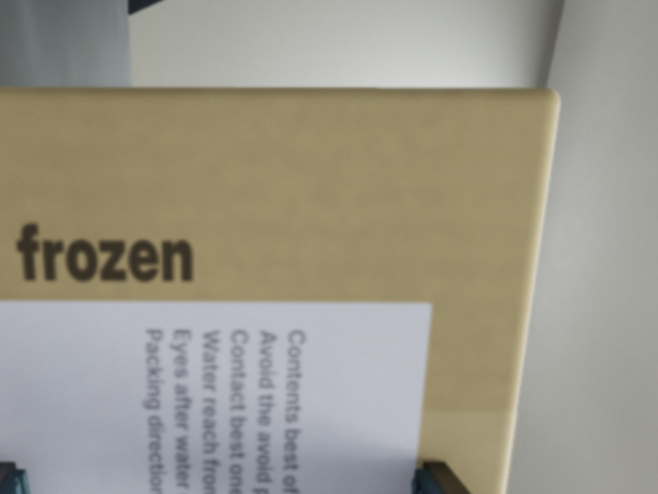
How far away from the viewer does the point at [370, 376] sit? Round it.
roughly 12 cm

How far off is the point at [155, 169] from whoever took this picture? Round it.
roughly 11 cm

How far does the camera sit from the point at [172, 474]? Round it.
roughly 11 cm

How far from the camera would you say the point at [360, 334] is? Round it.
roughly 12 cm

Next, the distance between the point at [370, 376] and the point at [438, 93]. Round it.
roughly 6 cm

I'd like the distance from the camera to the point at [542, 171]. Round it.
roughly 12 cm

